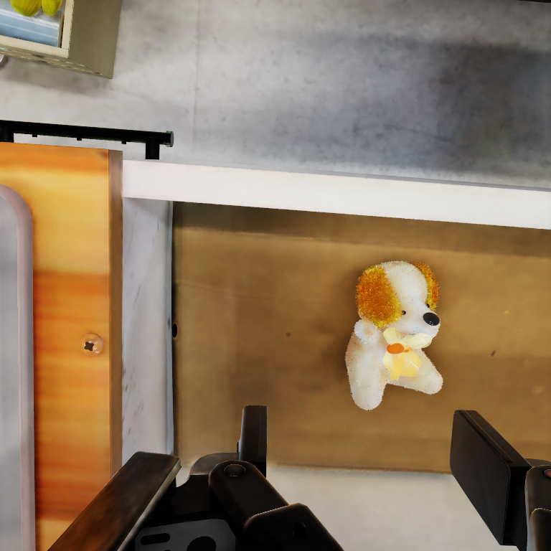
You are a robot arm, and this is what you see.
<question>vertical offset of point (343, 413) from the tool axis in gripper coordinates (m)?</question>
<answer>Down by 0.038 meters</answer>
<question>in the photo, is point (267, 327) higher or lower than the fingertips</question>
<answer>Higher</answer>
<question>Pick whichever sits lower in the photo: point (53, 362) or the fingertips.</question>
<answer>The fingertips</answer>
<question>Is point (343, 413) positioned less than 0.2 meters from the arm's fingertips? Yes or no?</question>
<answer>Yes</answer>
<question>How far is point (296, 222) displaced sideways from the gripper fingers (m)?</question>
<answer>Left by 0.016 meters</answer>
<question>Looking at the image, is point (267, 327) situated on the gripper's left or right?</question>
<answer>Left</answer>
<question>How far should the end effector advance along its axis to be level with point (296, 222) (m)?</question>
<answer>0.084 meters</answer>
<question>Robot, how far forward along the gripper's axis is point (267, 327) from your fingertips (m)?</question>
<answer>0.088 meters</answer>
